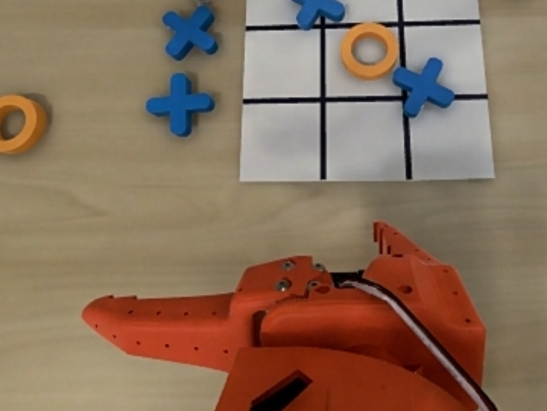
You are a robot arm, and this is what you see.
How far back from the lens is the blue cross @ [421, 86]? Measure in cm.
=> Roughly 22.4 cm.
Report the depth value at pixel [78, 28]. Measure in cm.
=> Roughly 30.7 cm.
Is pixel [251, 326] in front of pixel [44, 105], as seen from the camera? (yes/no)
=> Yes.
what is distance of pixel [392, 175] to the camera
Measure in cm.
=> Roughly 23.4 cm.
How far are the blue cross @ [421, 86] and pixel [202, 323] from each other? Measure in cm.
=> Roughly 20.0 cm.
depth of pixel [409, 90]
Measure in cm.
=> Roughly 23.2 cm.
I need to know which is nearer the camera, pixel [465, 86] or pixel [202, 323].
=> Pixel [202, 323].
